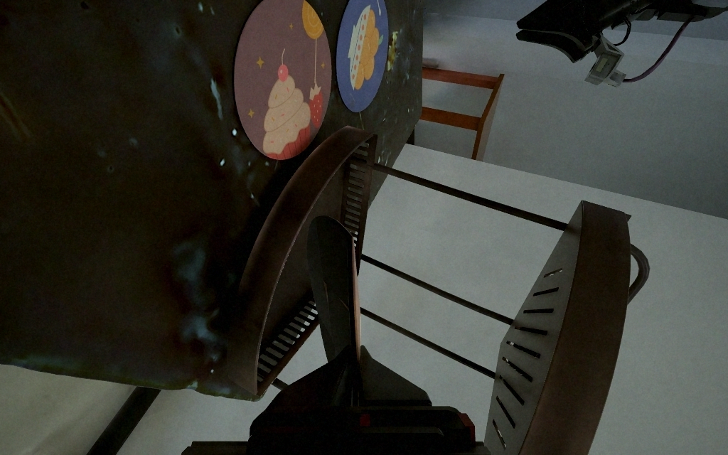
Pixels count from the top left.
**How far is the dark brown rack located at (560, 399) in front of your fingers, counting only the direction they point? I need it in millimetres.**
around 75 mm

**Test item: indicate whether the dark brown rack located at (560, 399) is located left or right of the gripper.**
right

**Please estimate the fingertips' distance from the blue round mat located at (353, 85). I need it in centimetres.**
around 39.9 cm

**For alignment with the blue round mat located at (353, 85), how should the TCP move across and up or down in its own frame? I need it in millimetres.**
left 10 mm, up 309 mm

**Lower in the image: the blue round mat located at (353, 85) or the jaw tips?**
the jaw tips

